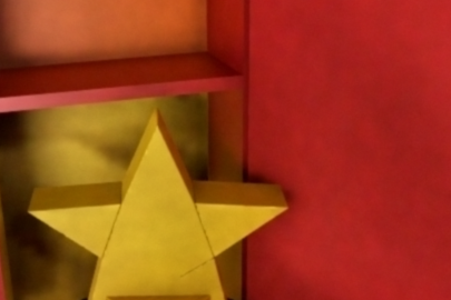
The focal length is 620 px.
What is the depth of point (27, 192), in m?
0.161
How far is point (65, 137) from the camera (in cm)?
15.9
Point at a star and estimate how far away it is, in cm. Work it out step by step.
Pixel: (154, 225)
Opposite edges: (31, 199), (224, 288)
Size in the image = √((224 − 31)² + (288 − 199)²) = 213 px
Actual size ≈ 4.6 cm
Distance = focal length × actual size / size in the image = 620 × 4.6 / 213 = 13.4 cm
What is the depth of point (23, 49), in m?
0.150
